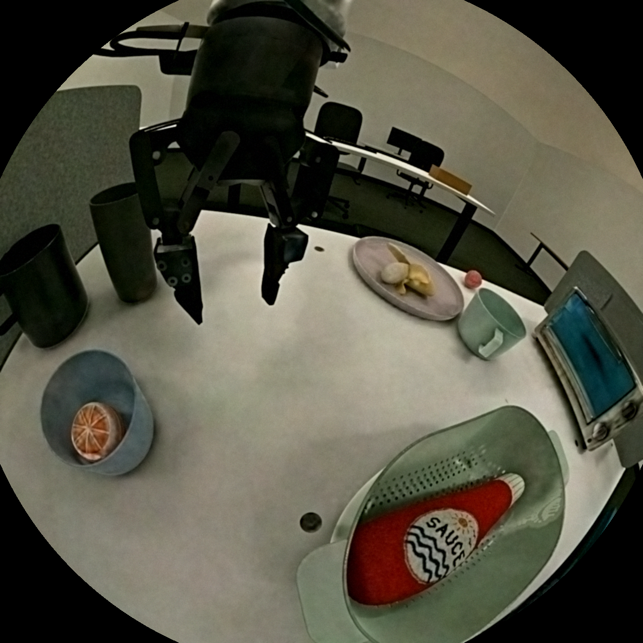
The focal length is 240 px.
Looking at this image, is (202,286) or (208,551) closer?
(208,551)

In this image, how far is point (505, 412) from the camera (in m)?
0.183

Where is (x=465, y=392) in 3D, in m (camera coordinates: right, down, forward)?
(0.216, 0.106, 0.309)

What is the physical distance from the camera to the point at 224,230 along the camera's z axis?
17.47 inches

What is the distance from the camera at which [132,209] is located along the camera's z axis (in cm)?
18.7

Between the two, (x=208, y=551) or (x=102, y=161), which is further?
(x=102, y=161)

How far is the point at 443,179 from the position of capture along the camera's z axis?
4.116 feet

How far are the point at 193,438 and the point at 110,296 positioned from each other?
25.3cm

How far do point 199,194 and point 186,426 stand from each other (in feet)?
0.654

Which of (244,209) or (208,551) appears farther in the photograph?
(244,209)

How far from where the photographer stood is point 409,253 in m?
0.574

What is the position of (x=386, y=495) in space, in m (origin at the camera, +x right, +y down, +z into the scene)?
(0.061, 0.165, 0.183)

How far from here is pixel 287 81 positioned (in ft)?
0.250

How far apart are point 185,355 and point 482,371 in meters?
0.447

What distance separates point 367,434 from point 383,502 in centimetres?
7.7

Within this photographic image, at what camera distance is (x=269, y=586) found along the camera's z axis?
0.109 meters

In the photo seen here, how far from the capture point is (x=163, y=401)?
20.0cm
